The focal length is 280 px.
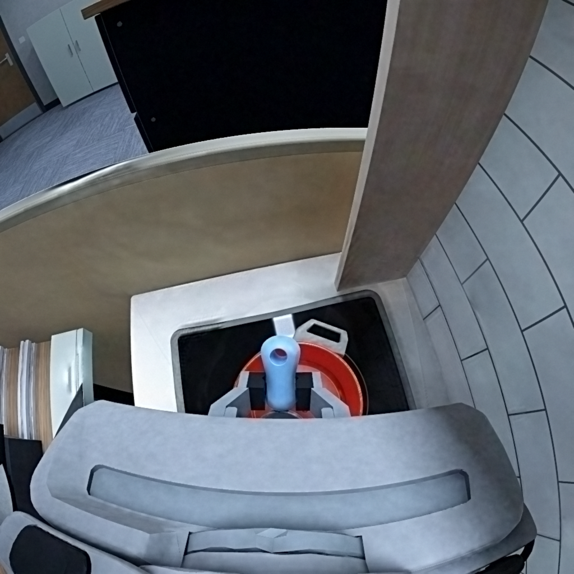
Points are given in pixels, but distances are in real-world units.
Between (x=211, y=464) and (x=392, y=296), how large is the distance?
0.694 feet

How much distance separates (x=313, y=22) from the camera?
293 millimetres

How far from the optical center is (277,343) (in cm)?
15.2

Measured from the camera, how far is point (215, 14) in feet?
0.839

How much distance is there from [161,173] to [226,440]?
14.4 cm

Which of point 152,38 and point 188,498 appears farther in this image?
point 152,38

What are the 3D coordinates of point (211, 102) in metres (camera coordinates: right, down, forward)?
(-0.128, -0.314, 0.394)

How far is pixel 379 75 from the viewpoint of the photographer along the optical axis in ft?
0.285

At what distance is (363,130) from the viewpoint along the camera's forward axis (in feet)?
0.506

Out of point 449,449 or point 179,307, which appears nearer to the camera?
point 449,449

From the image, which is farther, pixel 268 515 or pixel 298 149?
pixel 298 149

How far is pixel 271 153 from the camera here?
151mm

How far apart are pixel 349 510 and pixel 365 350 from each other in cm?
16.0

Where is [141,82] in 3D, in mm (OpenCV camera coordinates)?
(-232, -325, 321)

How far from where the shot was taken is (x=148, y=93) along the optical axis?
1.122 ft

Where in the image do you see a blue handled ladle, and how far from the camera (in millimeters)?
(276, 394), 152 millimeters

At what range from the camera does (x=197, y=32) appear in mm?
275

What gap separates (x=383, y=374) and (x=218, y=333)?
143 mm
